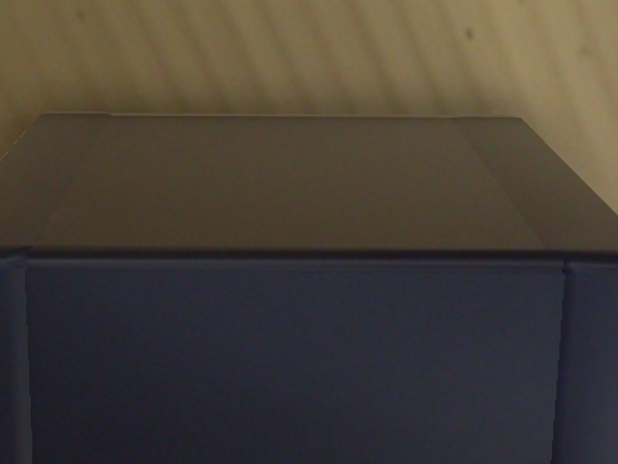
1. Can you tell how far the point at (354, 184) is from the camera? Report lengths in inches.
Somewhere near 5.0 inches.
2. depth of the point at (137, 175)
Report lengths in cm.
Around 12.8 centimeters.
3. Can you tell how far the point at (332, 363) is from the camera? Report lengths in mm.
105 millimeters.
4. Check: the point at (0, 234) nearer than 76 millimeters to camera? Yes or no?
No.
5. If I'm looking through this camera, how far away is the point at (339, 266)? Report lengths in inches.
It's 4.1 inches away.
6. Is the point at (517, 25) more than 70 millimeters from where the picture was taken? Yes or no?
Yes.
